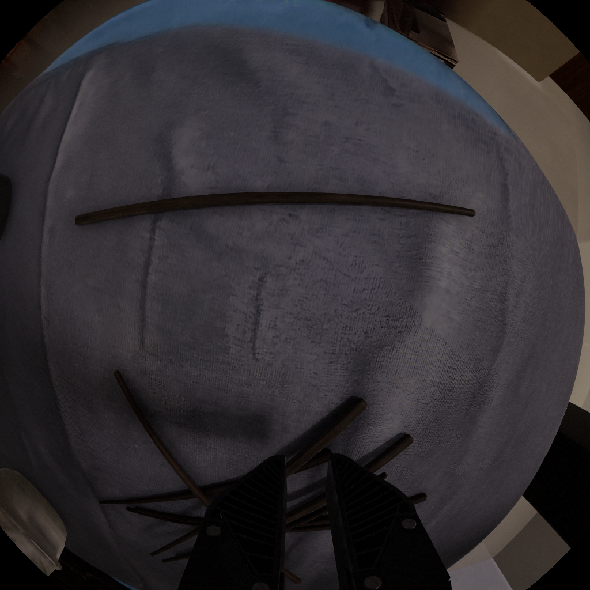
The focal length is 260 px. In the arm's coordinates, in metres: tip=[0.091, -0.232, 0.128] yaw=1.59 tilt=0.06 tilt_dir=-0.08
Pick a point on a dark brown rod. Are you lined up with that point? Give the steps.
Dark brown rod: at (323, 438)
Going straight down, the gripper lands at: (294, 428)
Error right in the image ≈ 0.016 m
Error up in the image ≈ 0.000 m
Image right, in the arm's axes = (cos(yaw), sin(yaw)) = (cos(1.59), sin(1.59)) = (-0.019, 1.000)
Image up, in the arm's axes = (-sin(yaw), cos(yaw)) = (-1.000, -0.019)
Move = error right × image right + error up × image up = 0.016 × (-0.019, 1.000) + 0.000 × (-1.000, -0.019) = (0.000, 0.016) m
Target = tip + move = (0.091, -0.232) + (0.000, 0.016) = (0.091, -0.216) m
Length of the move = √(0.000² + 0.016²) = 0.016 m
Lined up (within 0.02 m)? 0.016 < 0.02, so yes
